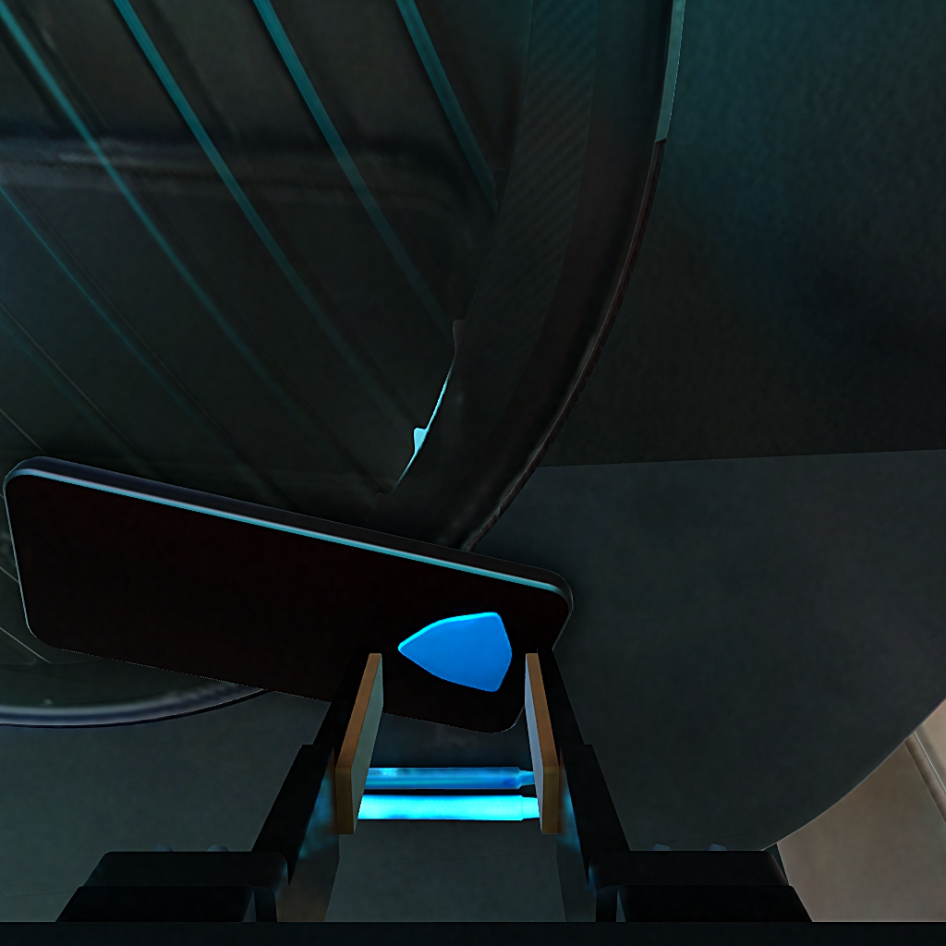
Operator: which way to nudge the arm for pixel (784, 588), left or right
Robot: right
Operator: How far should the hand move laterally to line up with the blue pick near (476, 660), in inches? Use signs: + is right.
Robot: 0.2
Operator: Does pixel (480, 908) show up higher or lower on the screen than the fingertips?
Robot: lower
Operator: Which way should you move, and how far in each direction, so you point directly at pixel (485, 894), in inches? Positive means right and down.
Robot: [0.4, 5.7]
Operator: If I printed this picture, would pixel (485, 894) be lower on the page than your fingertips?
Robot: yes
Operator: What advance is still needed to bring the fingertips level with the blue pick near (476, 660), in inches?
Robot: 0.3
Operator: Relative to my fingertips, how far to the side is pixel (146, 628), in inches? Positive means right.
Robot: -3.3
